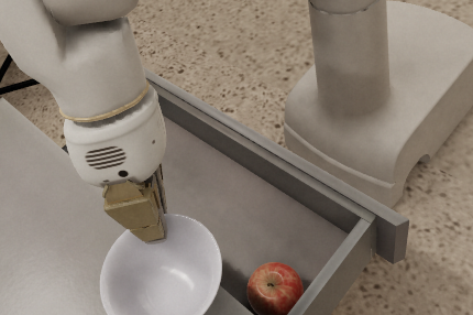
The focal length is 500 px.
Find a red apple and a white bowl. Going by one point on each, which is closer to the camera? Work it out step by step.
Red apple: pixel (283, 294), depth ≈ 68.2 cm
White bowl: pixel (132, 284), depth ≈ 52.0 cm
Compare the depths: 52.0 < 68.2
Closer: white bowl
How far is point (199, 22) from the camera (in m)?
2.053
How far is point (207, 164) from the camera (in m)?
0.931
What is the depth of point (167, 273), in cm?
53.6
